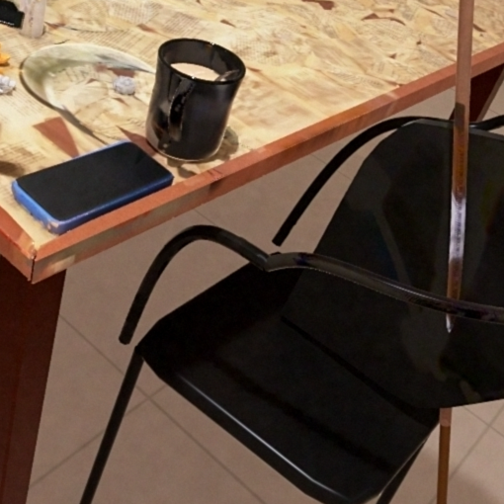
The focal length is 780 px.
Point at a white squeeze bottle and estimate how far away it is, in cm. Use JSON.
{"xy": [31, 20], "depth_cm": 87.8}
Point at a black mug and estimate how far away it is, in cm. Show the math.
Position in the image: (185, 77)
Opposite edges: (170, 157), (208, 41)
Apparent size = √((208 - 170)² + (157 - 41)²) = 122 px
Physical size ≈ 12.0 cm
Depth = focal length · physical size / apparent size = 780 · 12.0 / 122 = 76.7 cm
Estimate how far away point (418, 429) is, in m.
0.965
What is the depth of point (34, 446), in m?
0.915
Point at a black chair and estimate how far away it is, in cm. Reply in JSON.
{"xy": [344, 318], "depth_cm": 98.9}
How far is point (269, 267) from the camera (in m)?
0.773
